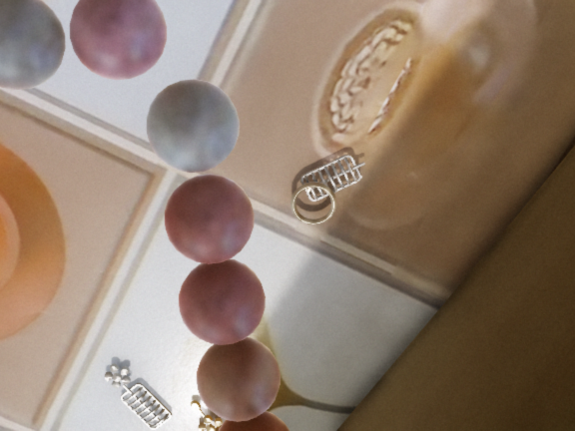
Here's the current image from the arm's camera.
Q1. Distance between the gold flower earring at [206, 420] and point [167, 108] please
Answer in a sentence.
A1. Measured point to point, the gold flower earring at [206, 420] and point [167, 108] are 20.9 cm apart.

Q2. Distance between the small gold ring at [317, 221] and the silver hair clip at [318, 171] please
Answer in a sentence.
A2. Measured point to point, the small gold ring at [317, 221] and the silver hair clip at [318, 171] are 1.5 cm apart.

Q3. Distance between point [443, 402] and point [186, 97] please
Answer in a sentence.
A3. Measured point to point, point [443, 402] and point [186, 97] are 16.7 cm apart.

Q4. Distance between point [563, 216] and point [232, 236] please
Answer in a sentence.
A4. Measured point to point, point [563, 216] and point [232, 236] are 16.7 cm apart.

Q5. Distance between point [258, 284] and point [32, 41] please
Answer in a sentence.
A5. Measured point to point, point [258, 284] and point [32, 41] are 3.3 cm apart.

